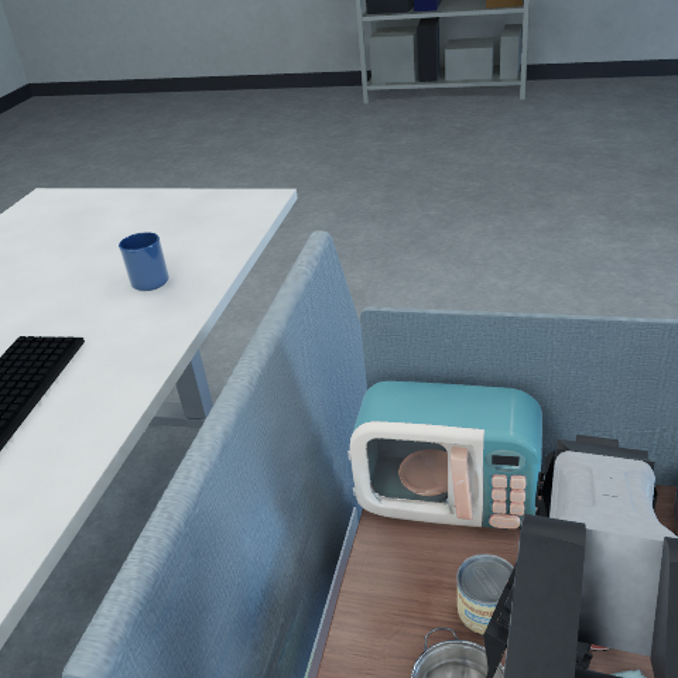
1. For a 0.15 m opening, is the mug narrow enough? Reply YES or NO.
YES
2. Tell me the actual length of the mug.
0.12 m
